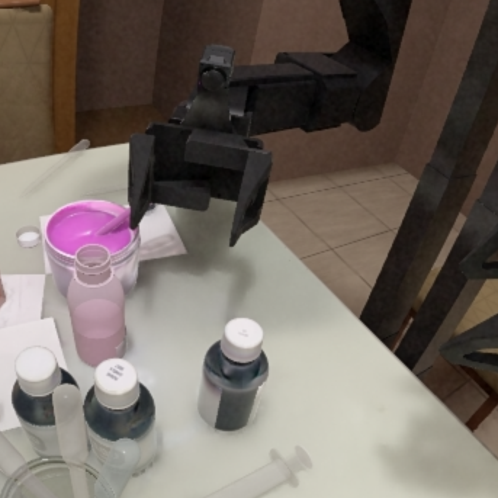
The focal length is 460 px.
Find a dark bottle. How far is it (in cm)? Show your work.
Pixel: (218, 389)
Edge pixels: (200, 381), (262, 394)
Apparent span = sqrt((262 - 200)^2 + (394 - 381)^2) = 63 px
Actual span: about 4.6 cm
Depth = focal length * actual span / apparent span = 460 * 4.6 / 63 = 33.6 cm
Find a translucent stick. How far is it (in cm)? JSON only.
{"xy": [105, 484], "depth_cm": 17.3}
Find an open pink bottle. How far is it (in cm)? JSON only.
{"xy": [98, 346], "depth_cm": 34.2}
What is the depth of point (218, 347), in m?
0.320
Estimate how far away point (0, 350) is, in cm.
34.1
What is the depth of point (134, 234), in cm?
42.9
